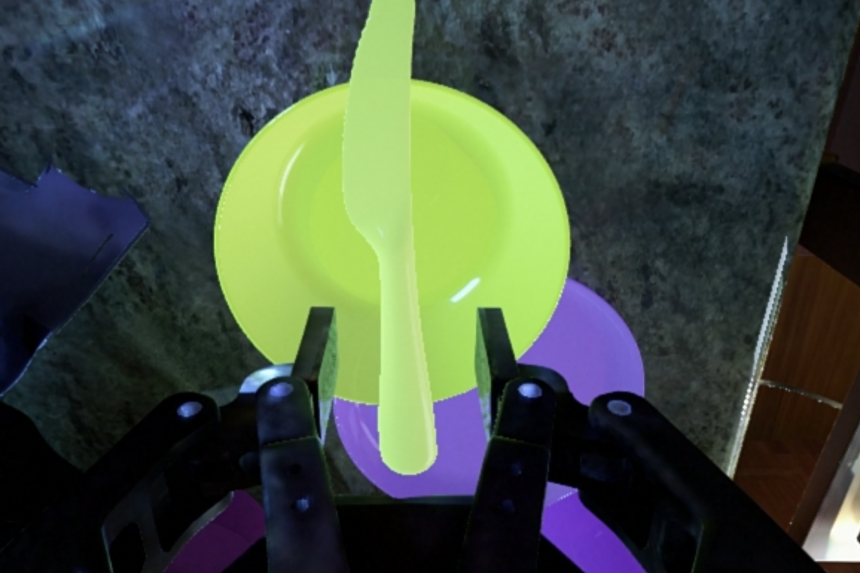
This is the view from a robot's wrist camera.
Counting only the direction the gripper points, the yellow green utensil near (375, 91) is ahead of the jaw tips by 2.7cm.
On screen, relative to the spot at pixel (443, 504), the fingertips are higher.
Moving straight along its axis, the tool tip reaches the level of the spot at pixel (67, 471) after 15.5cm.
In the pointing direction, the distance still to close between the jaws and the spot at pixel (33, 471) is 14.9cm.
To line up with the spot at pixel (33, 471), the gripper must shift left.
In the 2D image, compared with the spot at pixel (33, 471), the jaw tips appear higher.
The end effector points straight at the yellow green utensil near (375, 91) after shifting 0.9cm to the left and 6.6cm up.
